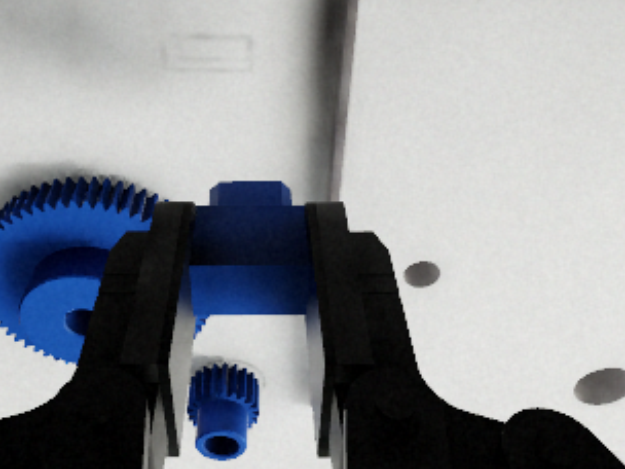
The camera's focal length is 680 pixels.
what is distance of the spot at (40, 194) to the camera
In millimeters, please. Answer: 163 mm or so.
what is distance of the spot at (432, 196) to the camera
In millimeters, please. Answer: 159 mm or so.
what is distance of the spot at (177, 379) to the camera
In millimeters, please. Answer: 103 mm or so.
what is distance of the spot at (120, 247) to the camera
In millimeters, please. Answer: 115 mm or so.
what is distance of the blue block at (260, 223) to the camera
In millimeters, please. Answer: 123 mm or so.
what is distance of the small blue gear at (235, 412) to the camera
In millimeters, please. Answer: 209 mm or so.
